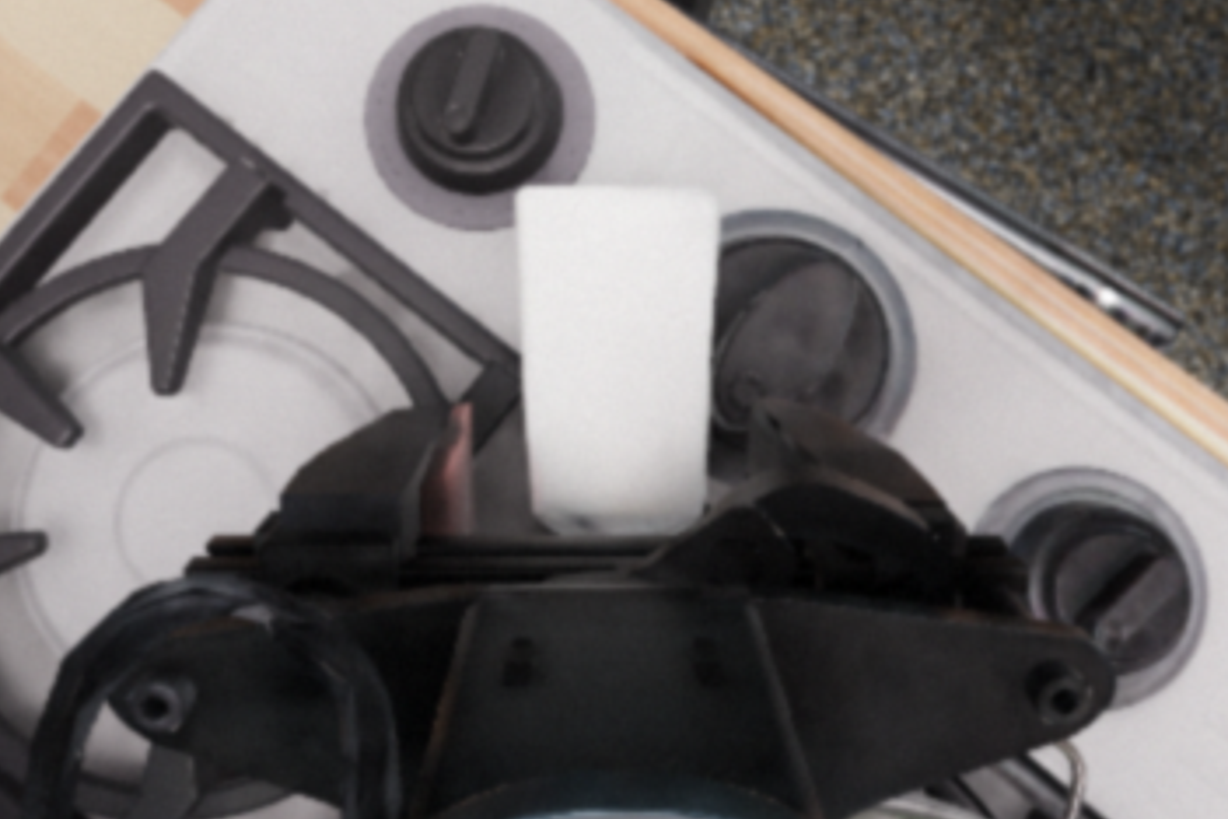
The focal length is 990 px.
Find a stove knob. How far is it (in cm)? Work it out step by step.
Pixel: (474, 138)
Endpoints: (479, 25), (479, 195)
Size in the image = 195 - 25 = 170 px
Actual size: about 3.3 cm
Depth = focal length * actual size / size in the image = 990 * 3.3 / 170 = 19.2 cm
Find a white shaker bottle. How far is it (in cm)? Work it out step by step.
Pixel: (631, 341)
Endpoints: (522, 360), (710, 360)
Size in the image = 710 - 522 = 188 px
Actual size: about 3.1 cm
Depth = focal length * actual size / size in the image = 990 * 3.1 / 188 = 16.3 cm
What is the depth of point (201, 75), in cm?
21.5
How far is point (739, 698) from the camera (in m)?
0.081
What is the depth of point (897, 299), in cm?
20.8
